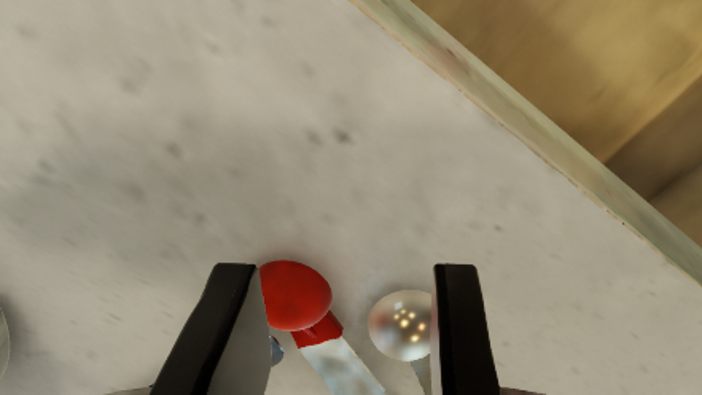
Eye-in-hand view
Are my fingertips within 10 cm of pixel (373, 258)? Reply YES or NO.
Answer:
YES
